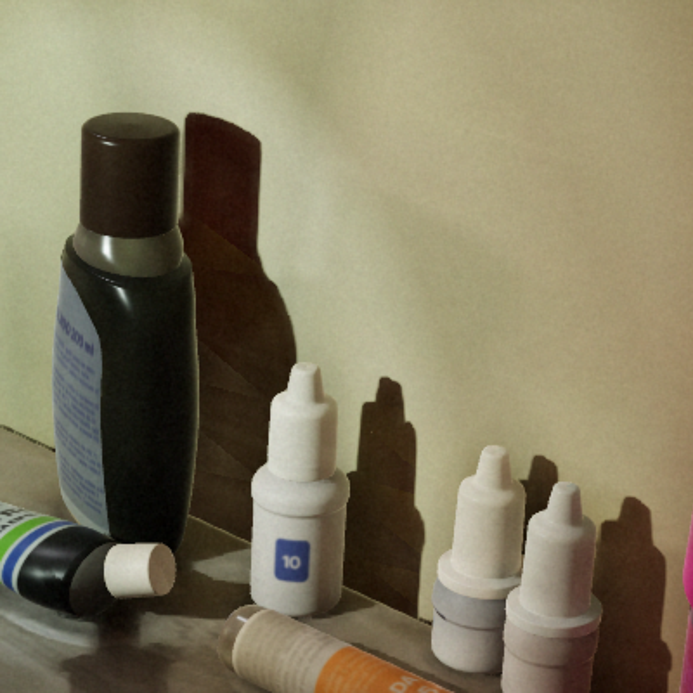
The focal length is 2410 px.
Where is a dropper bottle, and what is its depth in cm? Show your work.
Pixel: (290, 577)
Opposite edges: (253, 538), (344, 542)
Size in pixels = √((344 - 253)² + (542 - 538)²) = 91 px
Actual size ≈ 2.5 cm
Depth = focal length × actual size / size in pixels = 2410 × 2.5 / 91 = 66.2 cm
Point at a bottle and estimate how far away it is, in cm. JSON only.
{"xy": [132, 454], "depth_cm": 66.7}
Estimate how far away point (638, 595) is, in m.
0.639
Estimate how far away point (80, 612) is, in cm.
65.2
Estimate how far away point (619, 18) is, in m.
0.593
